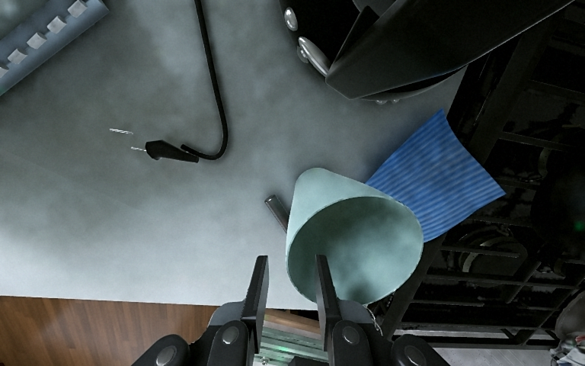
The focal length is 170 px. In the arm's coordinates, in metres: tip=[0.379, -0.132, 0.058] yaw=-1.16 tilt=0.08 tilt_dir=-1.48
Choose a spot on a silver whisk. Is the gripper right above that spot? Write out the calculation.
Silver whisk: at (279, 210)
Spot straight below the gripper: (289, 240)
Error right in the picture ~ -0.007 m
Error up in the picture ~ -0.021 m (measured parallel to the ground, though from here the point appears above the landing spot)
Picture right, in the arm's axes = (cos(yaw), sin(yaw)) = (cos(-1.16), sin(-1.16)) = (0.399, -0.917)
Picture up, in the arm's axes = (-sin(yaw), cos(yaw)) = (0.917, 0.399)
Move = error right * picture right + error up * picture up = -0.007 * (0.399, -0.917) + (-0.021) * (0.917, 0.399) = (-0.022, -0.002) m
New position = tip + move = (0.379, -0.132) + (-0.022, -0.002) = (0.357, -0.134) m
Distance to move = sqrt((-0.022)**2 + (-0.002)**2) = 0.022 m
Lined up (within 0.02 m)? 0.022 >= 0.02, so no
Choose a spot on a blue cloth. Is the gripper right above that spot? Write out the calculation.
Blue cloth: at (436, 174)
Spot straight below the gripper: (289, 240)
Error right in the picture ~ 0.182 m
Error up in the picture ~ 0.025 m
Picture right, in the arm's axes = (cos(yaw), sin(yaw)) = (cos(-1.16), sin(-1.16)) = (0.399, -0.917)
Picture up, in the arm's axes = (-sin(yaw), cos(yaw)) = (0.917, 0.399)
Move = error right * picture right + error up * picture up = 0.182 * (0.399, -0.917) + 0.025 * (0.917, 0.399) = (0.096, -0.157) m
New position = tip + move = (0.379, -0.132) + (0.096, -0.157) = (0.475, -0.289) m
Distance to move = sqrt(0.096**2 + (-0.157)**2) = 0.184 m
Lined up (within 0.02 m)? 0.184 >= 0.02, so no
